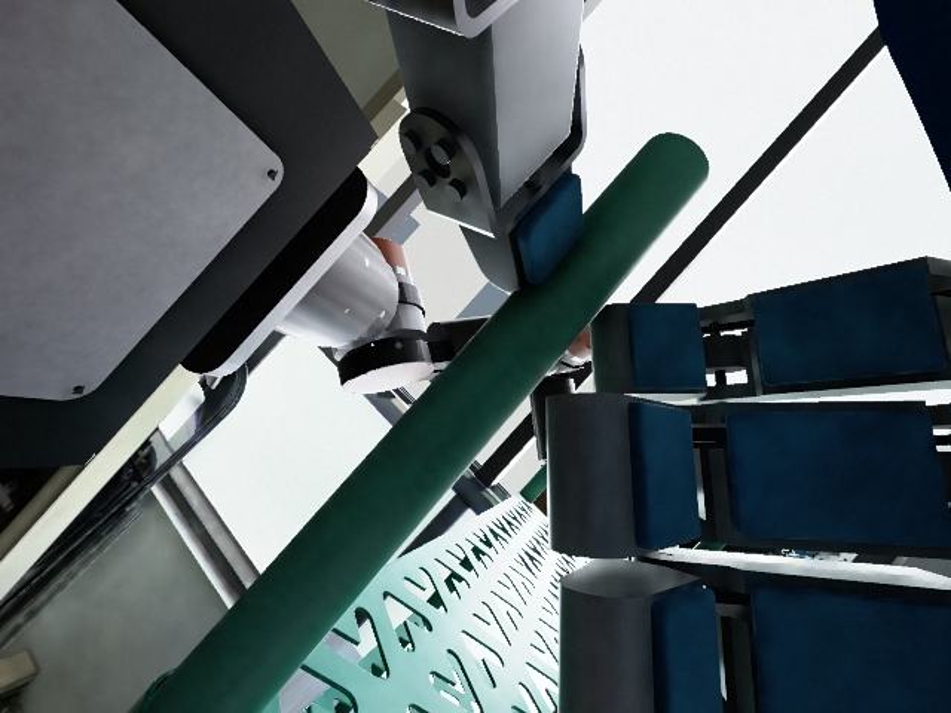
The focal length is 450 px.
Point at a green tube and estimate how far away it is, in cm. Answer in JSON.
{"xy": [231, 655], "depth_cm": 8.6}
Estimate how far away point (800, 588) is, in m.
0.08
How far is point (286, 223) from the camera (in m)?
0.28
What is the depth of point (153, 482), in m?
0.93
